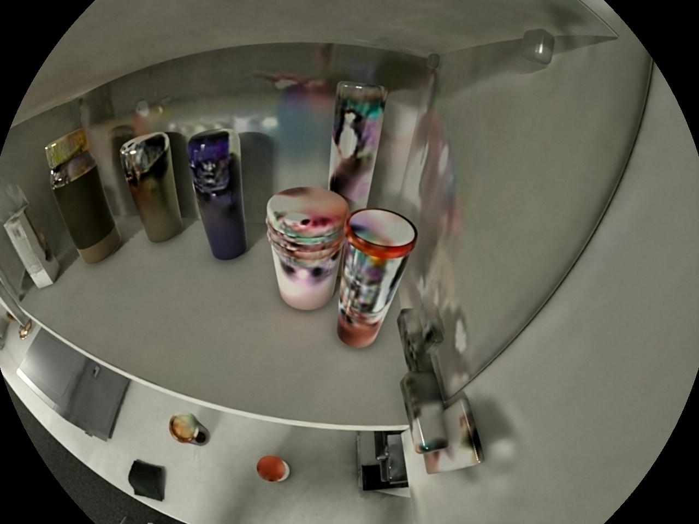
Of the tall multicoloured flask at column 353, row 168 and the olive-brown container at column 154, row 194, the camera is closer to the tall multicoloured flask.
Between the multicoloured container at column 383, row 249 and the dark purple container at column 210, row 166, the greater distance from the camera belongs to the dark purple container.
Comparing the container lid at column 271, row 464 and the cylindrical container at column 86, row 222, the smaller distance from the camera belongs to the cylindrical container.
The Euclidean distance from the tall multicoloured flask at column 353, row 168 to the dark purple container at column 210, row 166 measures 129 millimetres.
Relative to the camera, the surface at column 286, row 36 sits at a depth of 159 millimetres.
